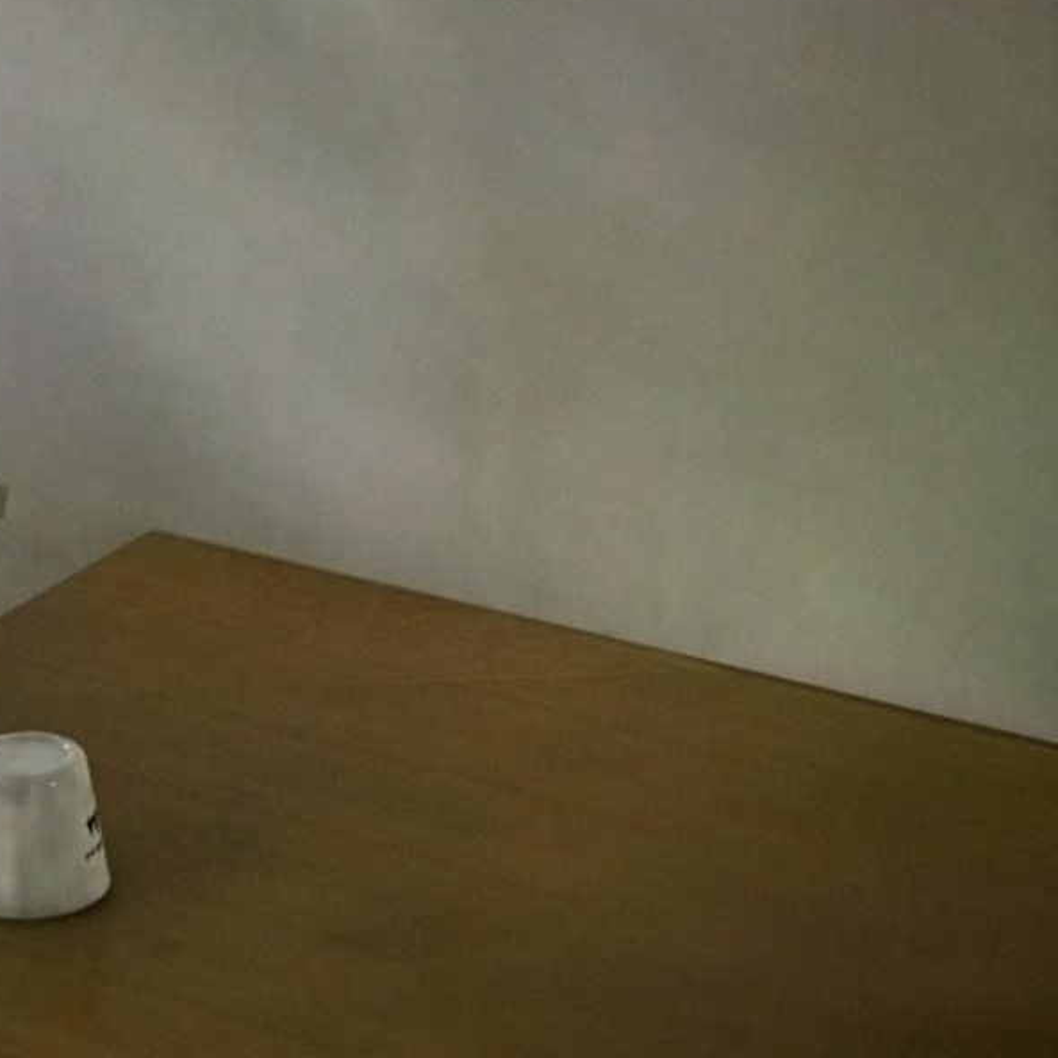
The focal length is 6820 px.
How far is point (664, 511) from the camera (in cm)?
444.6
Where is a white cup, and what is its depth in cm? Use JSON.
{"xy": [27, 818], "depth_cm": 412.2}
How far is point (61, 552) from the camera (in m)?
4.772
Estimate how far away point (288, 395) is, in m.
4.601
